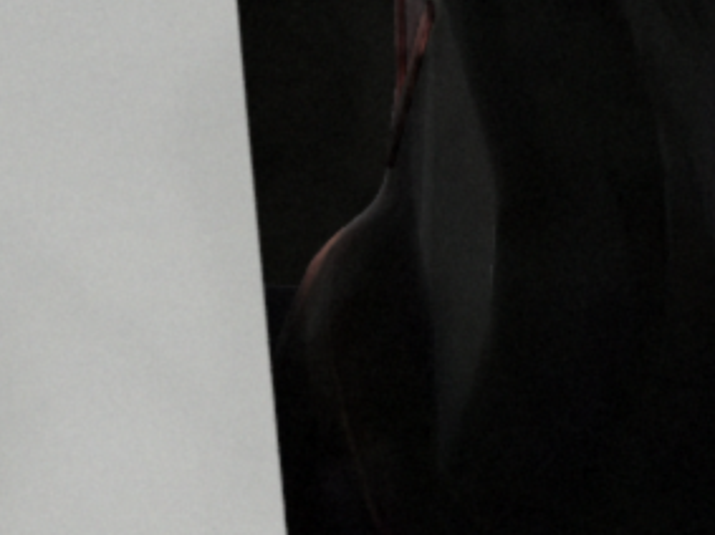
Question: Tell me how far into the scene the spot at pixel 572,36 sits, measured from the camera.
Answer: Around 0.555 m

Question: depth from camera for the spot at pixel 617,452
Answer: Around 0.555 m

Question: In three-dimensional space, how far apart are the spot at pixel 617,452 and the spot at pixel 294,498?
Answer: Around 0.176 m

